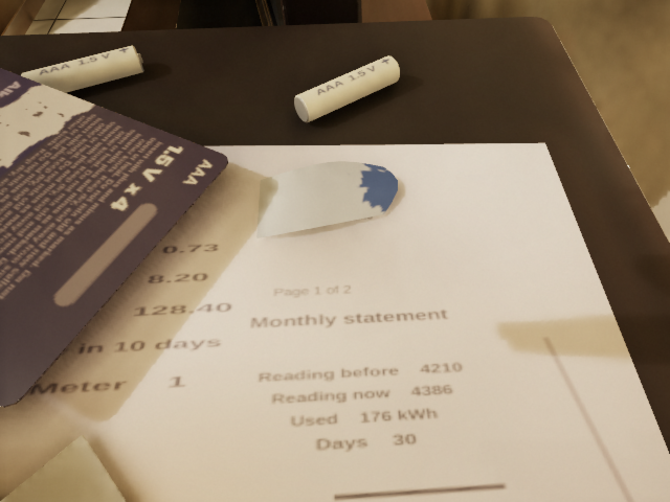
Find the distance between the spot at pixel 30,414 and the camera. Report lengths in m. Number only.
=> 0.108
Is the white battery near 340,92 at less than 0.4 m from the camera? (yes/no)
=> Yes
Tell which is farther away: the spot at pixel 26,122 or the spot at pixel 391,442.
=> spot at pixel 26,122
Where along the depth axis is the spot at pixel 598,197, counting from the camera? Report lengths in m. Number only.
=> 0.146
Is the spot at pixel 299,369 more distant from the camera than 0.3 m? (yes/no)
=> No
From where this photo was taken, how far away is the spot at pixel 67,393? Report lengths in m. Number only.
=> 0.111
What's the camera's distance to the spot at pixel 324,56? Report lengths in m. Number only.
=> 0.190
How far is the spot at pixel 598,197 away from the spot at pixel 67,393? Report lengths in m. Number only.
=> 0.167
